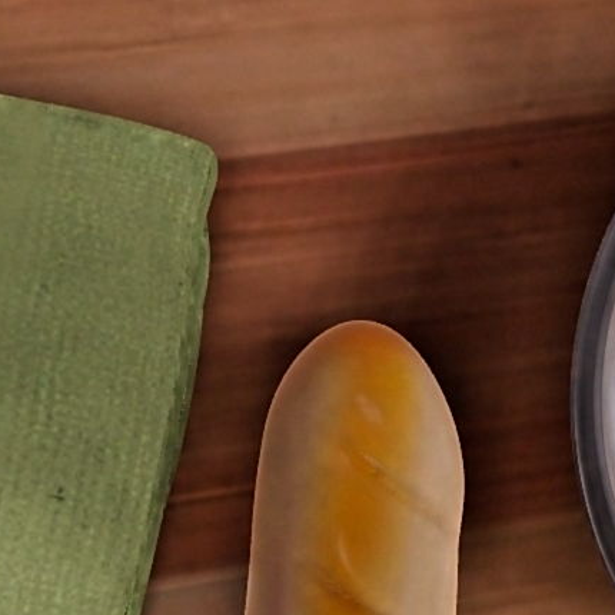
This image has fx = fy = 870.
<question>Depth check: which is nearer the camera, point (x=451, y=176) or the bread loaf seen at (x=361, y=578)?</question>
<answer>That would be the bread loaf seen at (x=361, y=578).</answer>
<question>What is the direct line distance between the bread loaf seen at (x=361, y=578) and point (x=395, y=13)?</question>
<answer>Best guess: 82 mm.</answer>
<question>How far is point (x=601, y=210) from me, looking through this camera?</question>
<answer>134 mm, roughly.</answer>
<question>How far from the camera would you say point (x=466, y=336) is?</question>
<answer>I'd estimate 133 mm.</answer>
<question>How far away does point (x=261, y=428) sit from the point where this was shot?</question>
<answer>Depth: 131 mm.</answer>
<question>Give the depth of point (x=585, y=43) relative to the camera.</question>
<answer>Depth: 134 mm.</answer>
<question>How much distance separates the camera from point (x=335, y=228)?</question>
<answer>Around 132 mm.</answer>
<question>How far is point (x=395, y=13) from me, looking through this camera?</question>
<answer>The depth is 132 mm.</answer>
